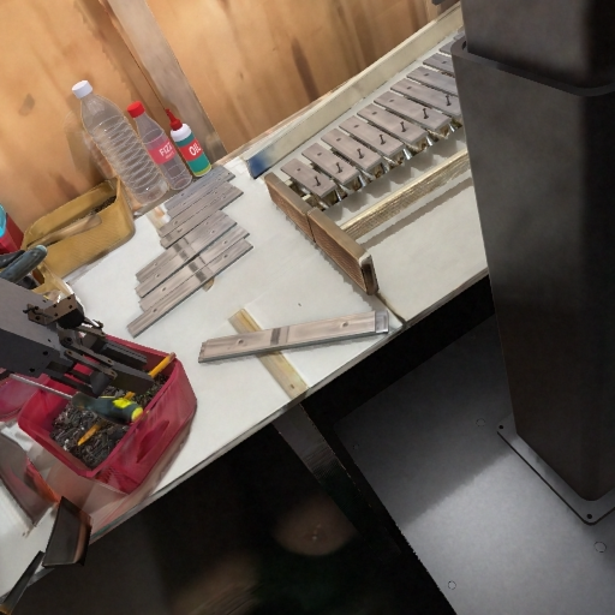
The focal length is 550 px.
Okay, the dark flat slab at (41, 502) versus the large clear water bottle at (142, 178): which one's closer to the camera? The dark flat slab
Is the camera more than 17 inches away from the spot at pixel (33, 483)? Yes
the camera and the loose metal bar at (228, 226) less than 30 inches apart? No
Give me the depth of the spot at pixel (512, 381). 26.5 inches
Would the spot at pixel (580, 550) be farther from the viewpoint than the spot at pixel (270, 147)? No
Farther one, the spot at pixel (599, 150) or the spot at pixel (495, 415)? The spot at pixel (495, 415)
